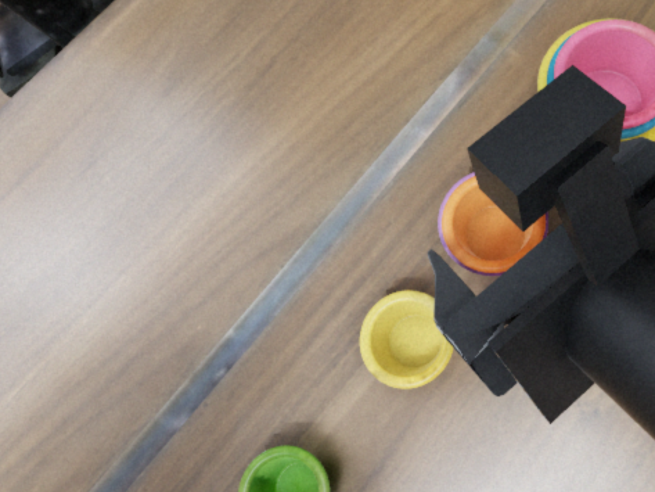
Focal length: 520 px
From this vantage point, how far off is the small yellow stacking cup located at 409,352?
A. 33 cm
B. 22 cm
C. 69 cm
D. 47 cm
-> A
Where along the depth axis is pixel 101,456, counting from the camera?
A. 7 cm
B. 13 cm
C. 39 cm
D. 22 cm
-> C
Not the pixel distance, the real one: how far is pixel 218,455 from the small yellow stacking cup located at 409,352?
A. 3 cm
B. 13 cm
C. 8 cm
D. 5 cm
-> B
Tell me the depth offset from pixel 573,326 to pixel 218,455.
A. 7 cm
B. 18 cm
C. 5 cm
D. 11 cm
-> B
